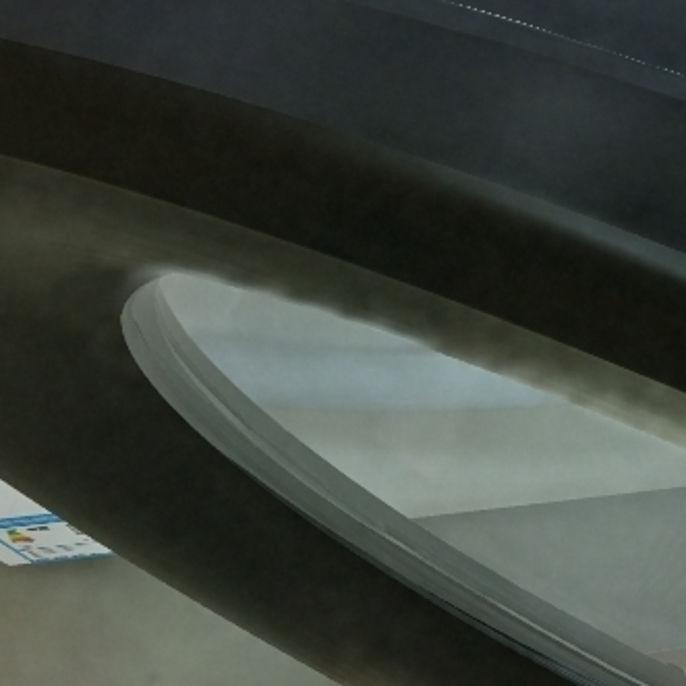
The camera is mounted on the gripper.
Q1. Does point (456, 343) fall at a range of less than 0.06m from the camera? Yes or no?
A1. no

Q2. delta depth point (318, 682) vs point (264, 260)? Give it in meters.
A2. 0.651

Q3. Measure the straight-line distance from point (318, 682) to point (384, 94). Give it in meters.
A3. 0.703

